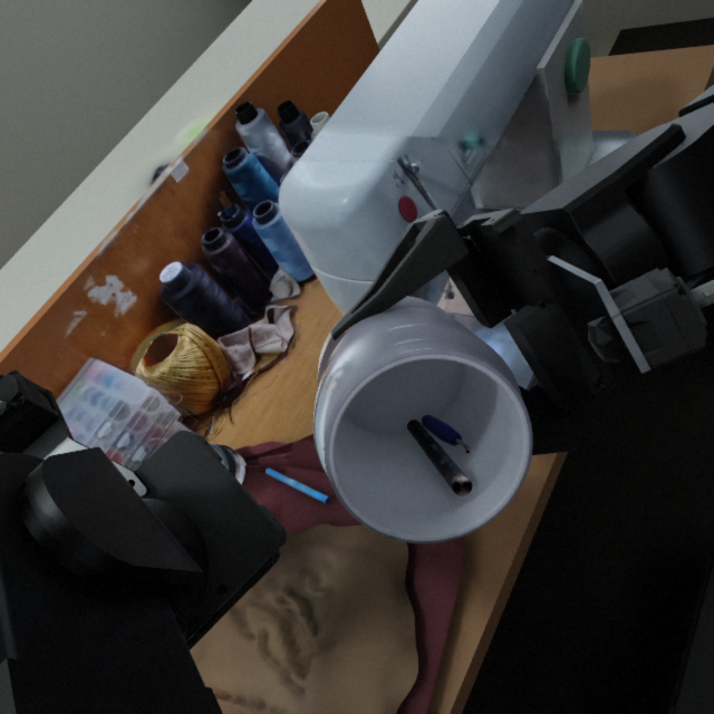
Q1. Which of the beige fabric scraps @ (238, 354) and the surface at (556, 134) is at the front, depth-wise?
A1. the surface at (556, 134)

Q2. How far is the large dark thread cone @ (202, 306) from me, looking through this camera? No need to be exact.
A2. approximately 0.67 m

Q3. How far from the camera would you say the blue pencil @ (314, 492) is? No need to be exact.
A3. approximately 0.52 m

